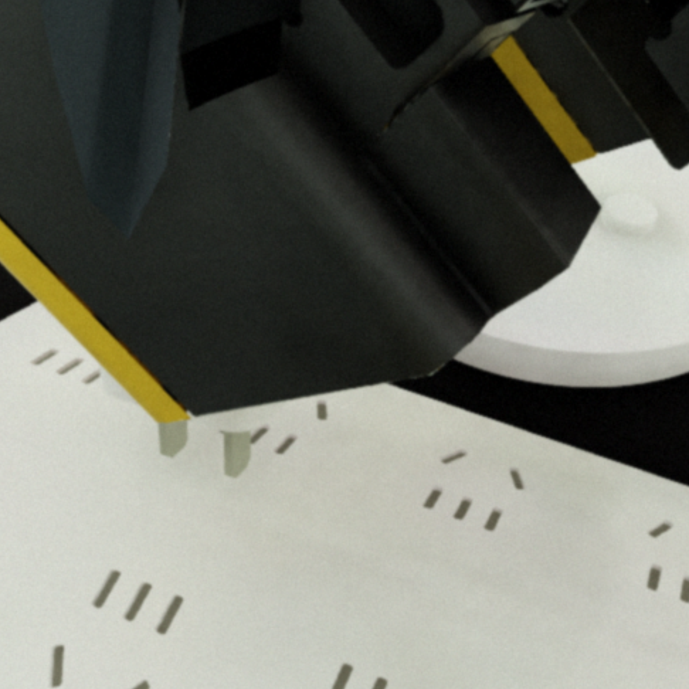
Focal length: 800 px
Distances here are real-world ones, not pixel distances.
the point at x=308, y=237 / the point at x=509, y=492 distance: 0.098 m
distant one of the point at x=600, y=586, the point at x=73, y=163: the point at x=600, y=586
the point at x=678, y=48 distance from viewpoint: 0.068 m
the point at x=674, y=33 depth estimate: 0.068 m
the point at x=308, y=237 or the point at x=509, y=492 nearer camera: the point at x=308, y=237
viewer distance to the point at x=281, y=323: 0.082 m
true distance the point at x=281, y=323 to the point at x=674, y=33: 0.044 m
